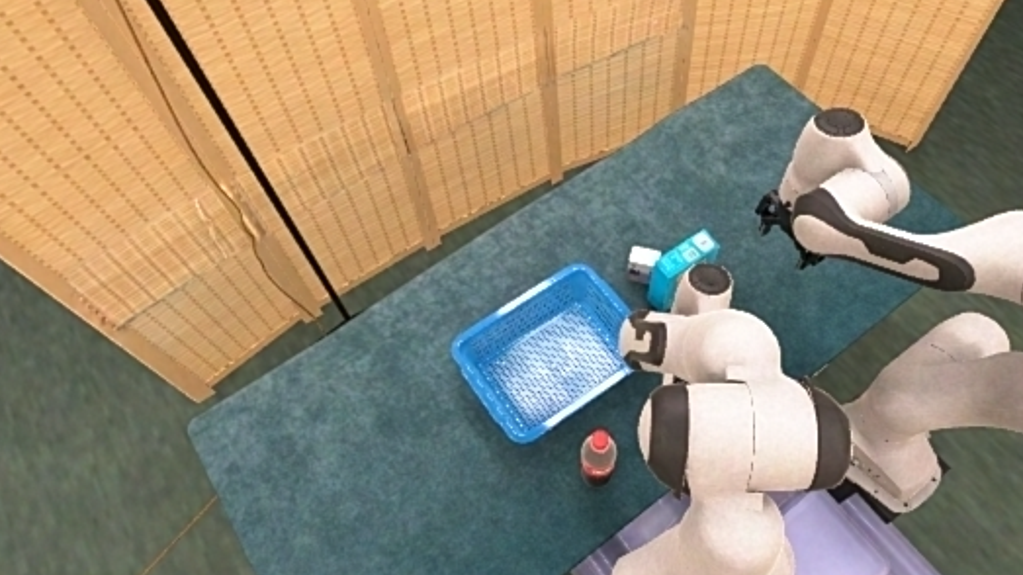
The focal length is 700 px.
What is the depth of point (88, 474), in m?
2.12
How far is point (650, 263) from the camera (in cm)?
152.8
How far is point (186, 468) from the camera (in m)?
2.12
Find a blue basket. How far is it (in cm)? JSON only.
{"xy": [489, 388], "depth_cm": 146.3}
